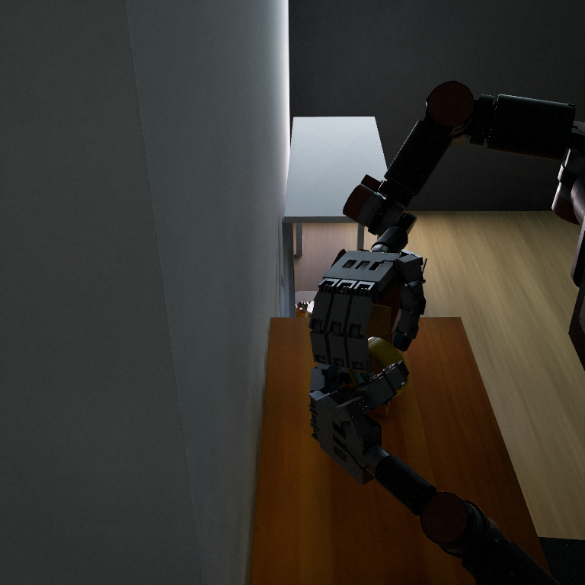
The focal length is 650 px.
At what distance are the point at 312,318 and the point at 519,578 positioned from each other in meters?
0.461

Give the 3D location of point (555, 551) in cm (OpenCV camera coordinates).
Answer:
(62.2, 61.3, 153.4)

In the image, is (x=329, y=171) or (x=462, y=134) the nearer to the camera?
(x=462, y=134)

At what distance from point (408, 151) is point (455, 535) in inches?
27.38

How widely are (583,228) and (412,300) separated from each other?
298 millimetres

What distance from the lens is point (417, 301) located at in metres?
1.069

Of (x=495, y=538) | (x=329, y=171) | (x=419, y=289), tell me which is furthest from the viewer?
(x=329, y=171)

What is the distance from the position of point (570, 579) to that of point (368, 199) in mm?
990

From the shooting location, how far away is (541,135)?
1214mm

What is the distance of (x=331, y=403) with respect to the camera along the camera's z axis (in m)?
1.020

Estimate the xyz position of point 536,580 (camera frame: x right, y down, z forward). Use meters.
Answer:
(0.296, 0.349, 0.785)

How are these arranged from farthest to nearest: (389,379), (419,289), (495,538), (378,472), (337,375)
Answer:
(337,375) → (419,289) → (389,379) → (378,472) → (495,538)

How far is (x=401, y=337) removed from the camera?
1085mm

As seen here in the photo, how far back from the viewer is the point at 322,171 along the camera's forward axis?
255.4 cm

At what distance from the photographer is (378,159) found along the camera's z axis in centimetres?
265.2

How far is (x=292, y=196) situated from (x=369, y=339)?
1.334m

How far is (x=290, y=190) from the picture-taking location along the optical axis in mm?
2410

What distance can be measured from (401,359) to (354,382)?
0.108 metres

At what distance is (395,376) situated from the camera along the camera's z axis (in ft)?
3.334

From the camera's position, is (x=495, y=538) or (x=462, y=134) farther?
(x=462, y=134)

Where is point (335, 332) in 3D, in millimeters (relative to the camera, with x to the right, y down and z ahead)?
(67, 63, 1015)

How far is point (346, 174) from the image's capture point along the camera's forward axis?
8.299 ft
